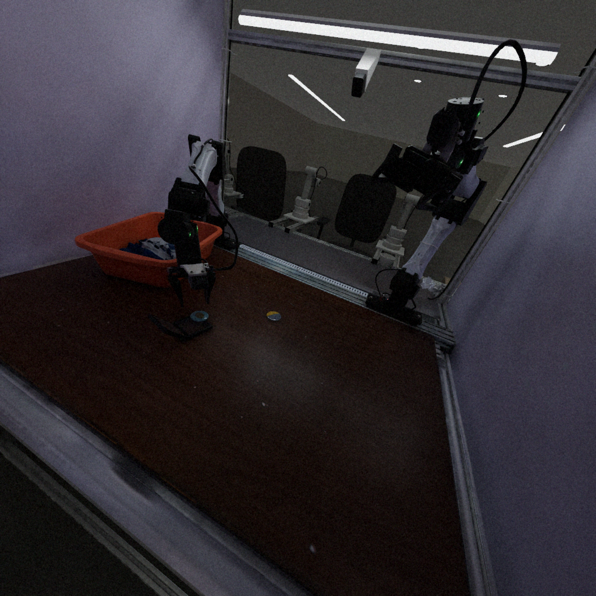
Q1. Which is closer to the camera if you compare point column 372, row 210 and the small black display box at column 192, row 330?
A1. small black display box at column 192, row 330

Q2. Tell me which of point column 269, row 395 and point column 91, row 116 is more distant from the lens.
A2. point column 91, row 116

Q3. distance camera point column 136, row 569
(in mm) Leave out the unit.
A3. 629

